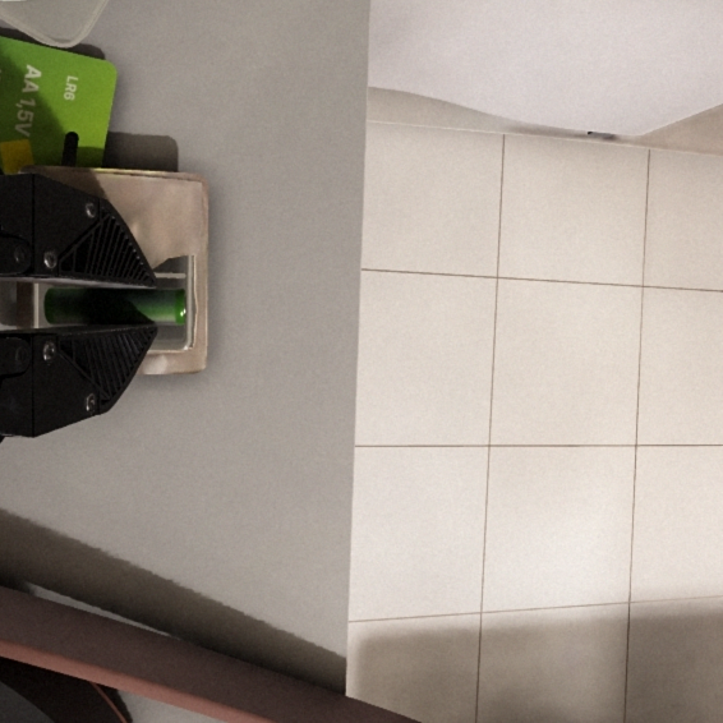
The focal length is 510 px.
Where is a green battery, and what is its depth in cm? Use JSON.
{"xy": [82, 308], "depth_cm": 18.5}
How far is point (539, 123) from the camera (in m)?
1.303
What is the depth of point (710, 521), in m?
1.477
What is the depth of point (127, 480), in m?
0.204
